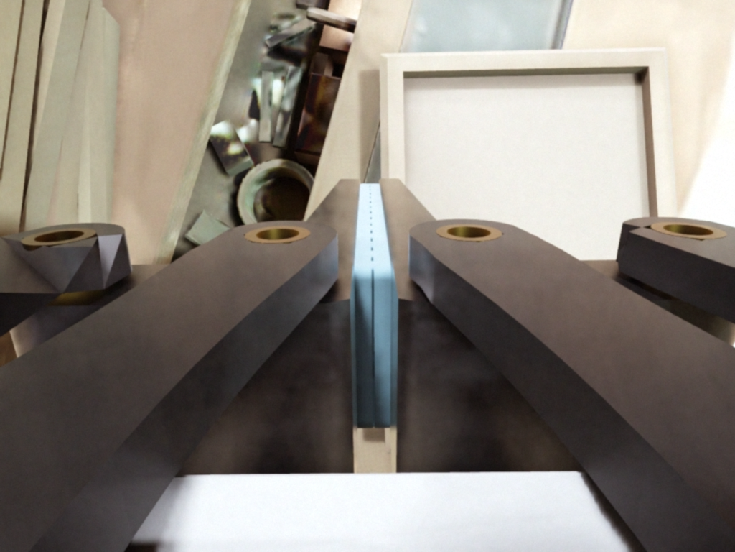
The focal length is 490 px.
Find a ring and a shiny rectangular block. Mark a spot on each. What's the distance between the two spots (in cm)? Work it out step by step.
Ring: at (250, 187), depth ~ 29.6 cm
Shiny rectangular block: at (232, 141), depth ~ 30.3 cm
Difference in the image plane ~ 3.2 cm
Depth difference = 30.3 - 29.6 = 0.7 cm
Distance = sqrt(difference in the image plane**2 + depth difference**2) = sqrt(3.2**2 + 0.7**2) = 3.3 cm
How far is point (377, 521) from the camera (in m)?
0.022
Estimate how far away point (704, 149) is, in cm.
23.1
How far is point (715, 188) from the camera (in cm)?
23.0
